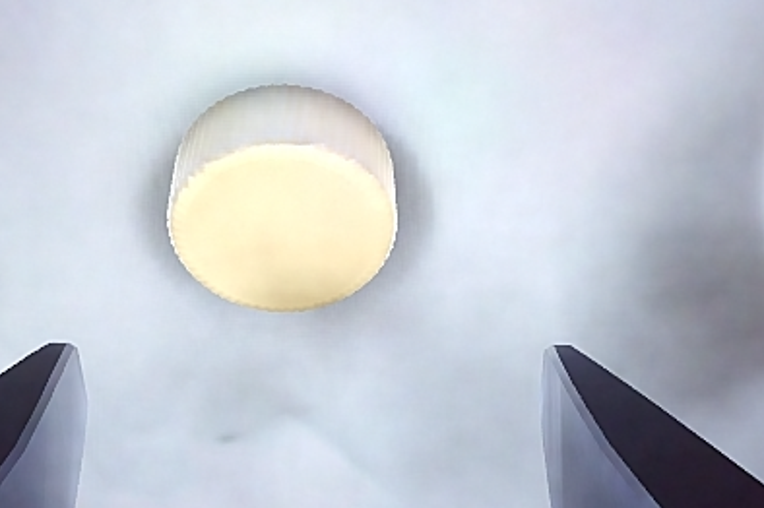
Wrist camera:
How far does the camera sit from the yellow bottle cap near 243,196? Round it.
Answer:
I'd say 14 cm.
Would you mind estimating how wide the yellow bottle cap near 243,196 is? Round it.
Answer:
Probably around 3 cm.
